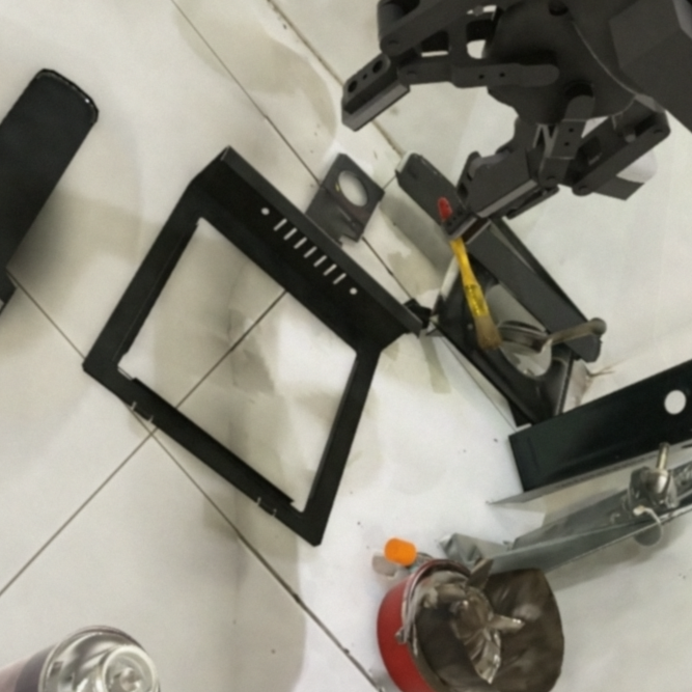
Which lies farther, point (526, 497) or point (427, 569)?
point (526, 497)

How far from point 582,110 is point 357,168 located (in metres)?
0.749

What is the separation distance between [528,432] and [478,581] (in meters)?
0.269

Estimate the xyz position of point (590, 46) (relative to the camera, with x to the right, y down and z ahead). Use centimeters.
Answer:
(9.9, -12.2, 43.9)

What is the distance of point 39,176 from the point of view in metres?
0.902

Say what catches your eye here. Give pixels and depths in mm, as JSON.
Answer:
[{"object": "dark plate", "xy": [333, 214], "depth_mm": 1154}]

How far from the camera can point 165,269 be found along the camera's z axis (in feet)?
3.139

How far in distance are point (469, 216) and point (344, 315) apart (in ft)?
0.527

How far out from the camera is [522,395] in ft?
3.884

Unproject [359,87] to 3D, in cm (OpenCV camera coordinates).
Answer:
(0.6, -11.6, 49.0)

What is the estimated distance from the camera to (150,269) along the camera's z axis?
945mm

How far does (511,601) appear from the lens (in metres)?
0.989

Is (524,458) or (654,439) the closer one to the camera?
(654,439)

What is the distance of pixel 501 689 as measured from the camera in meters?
0.940

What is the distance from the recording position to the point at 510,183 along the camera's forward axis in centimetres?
54.2

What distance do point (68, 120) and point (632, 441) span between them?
24.74 inches

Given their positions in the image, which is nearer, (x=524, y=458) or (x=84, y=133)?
(x=84, y=133)

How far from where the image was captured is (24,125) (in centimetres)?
91.4
